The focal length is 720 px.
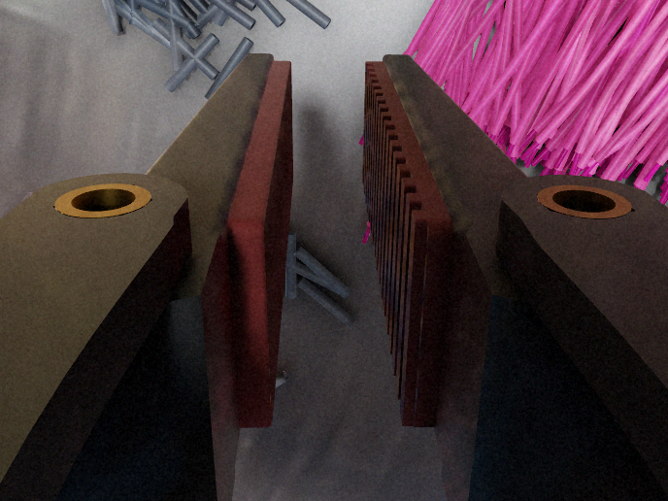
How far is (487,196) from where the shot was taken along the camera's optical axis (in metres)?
0.062

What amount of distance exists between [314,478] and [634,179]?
0.136 metres

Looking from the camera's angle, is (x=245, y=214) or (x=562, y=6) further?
(x=562, y=6)

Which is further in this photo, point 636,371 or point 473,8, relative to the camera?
point 473,8

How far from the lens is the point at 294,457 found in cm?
23.7

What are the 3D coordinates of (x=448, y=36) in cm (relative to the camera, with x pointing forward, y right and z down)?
(18.2, 2.9, -5.4)

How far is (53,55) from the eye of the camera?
0.206m

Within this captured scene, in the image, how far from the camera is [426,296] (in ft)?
0.201

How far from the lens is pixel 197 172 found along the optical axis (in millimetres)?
67

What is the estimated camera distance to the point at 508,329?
1.81 inches

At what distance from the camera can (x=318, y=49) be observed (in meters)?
0.197

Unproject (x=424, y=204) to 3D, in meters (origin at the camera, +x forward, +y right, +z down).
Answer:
(0.062, 0.008, -0.004)

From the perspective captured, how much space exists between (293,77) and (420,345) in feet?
0.489

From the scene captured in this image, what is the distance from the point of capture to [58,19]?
0.203 metres

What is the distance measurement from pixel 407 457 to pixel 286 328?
5.8 cm

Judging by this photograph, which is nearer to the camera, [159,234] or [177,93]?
[159,234]

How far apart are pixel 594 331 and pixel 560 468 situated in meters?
0.019
